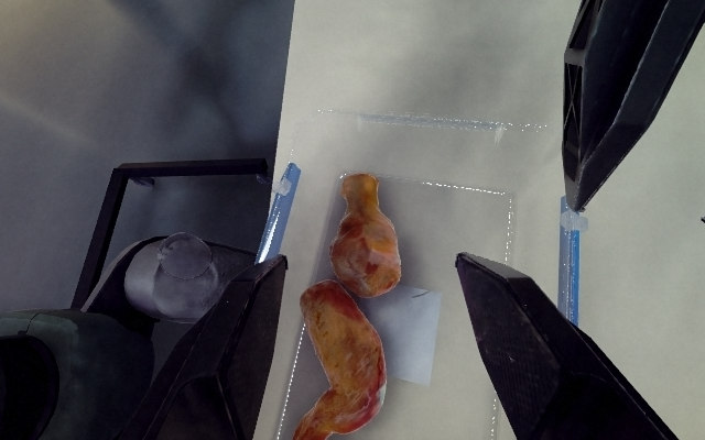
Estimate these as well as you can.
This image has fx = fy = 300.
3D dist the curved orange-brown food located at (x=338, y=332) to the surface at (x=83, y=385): 25.0 centimeters.
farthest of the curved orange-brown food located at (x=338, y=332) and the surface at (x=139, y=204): The surface at (x=139, y=204).
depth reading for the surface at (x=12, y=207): 135.3 centimeters.
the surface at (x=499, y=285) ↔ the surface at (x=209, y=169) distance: 110.1 centimeters.
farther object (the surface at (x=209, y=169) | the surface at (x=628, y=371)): The surface at (x=209, y=169).
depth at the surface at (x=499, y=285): 7.2 centimeters.
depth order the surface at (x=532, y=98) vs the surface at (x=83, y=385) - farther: The surface at (x=83, y=385).
